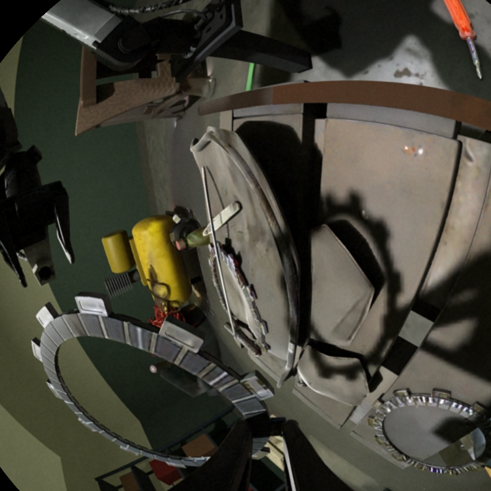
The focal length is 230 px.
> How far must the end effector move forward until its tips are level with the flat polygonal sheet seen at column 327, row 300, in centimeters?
6.7 cm
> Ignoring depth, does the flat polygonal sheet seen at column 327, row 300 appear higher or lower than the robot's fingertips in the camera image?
higher
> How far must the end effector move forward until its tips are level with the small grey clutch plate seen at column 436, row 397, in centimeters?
2.3 cm
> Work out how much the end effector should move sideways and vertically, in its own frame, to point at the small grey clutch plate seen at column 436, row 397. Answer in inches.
right 4.1 in, then down 0.7 in
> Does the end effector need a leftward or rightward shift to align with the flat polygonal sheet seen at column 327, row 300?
right
